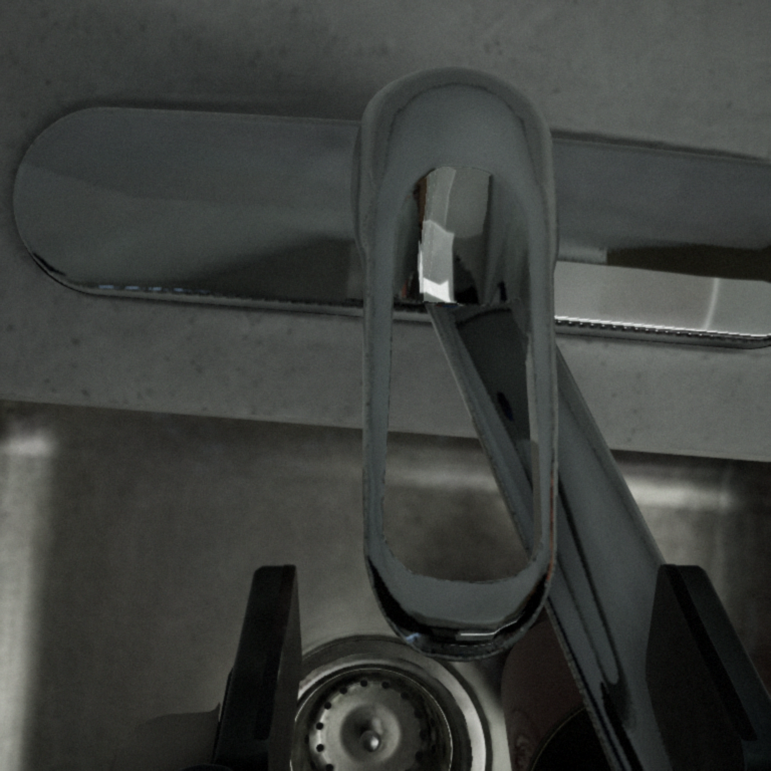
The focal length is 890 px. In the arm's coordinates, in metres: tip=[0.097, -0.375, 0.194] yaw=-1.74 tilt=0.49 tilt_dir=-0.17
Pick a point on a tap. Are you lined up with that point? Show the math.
Tap: at (459, 225)
Where the gripper would land: (412, 474)
Error right in the image ~ 0.001 m
Error up in the image ~ 0.068 m
Image right, in the arm's axes = (cos(yaw), sin(yaw)) = (cos(-1.74), sin(-1.74)) = (-0.168, -0.986)
Image up, in the arm's axes = (-sin(yaw), cos(yaw)) = (0.986, -0.168)
Move = error right * image right + error up * image up = 0.001 * (-0.168, -0.986) + 0.068 * (0.986, -0.168) = (0.067, -0.012) m
Target = tip + move = (0.097, -0.375) + (0.067, -0.012) = (0.164, -0.387) m
Length of the move = sqrt(0.067**2 + (-0.012)**2) = 0.068 m
Lined up (within 0.02 m)? 0.068 >= 0.02, so no
